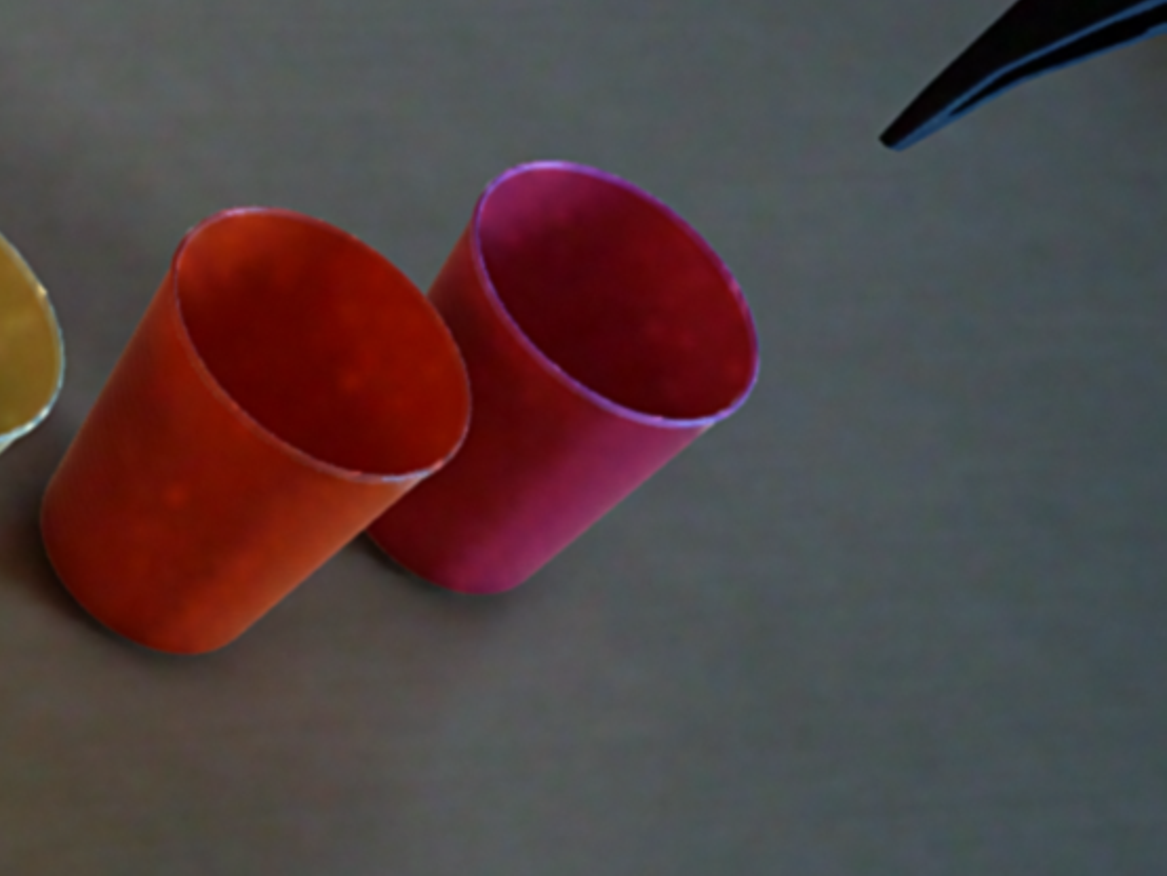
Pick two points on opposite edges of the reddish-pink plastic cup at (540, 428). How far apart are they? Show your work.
Actual size ≈ 10.1 cm
Edges: (452, 590), (663, 204)
Apparent size = sqrt((663 - 452)^2 + (590 - 204)^2) = 440 px
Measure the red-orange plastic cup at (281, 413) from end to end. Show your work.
Actual size ≈ 10.1 cm
Edges: (154, 648), (372, 248)
Apparent size = sqrt((372 - 154)^2 + (648 - 248)^2) = 456 px
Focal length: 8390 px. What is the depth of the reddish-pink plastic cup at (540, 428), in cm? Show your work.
Distance = focal length * actual size / apparent size = 8390 * 10.1 / 440 = 192.6 cm
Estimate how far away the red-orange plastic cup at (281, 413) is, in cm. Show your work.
Distance = focal length * actual size / apparent size = 8390 * 10.1 / 456 = 185.8 cm
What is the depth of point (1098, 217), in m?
2.154
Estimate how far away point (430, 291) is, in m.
1.906
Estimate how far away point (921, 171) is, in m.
2.128
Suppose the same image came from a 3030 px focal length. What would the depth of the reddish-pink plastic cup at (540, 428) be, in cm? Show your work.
Distance = focal length * actual size / apparent size = 3030 * 10.1 / 440 = 69.6 cm
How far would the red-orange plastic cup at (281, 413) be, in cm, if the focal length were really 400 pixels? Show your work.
Distance = focal length * actual size / apparent size = 400 * 10.1 / 456 = 8.9 cm
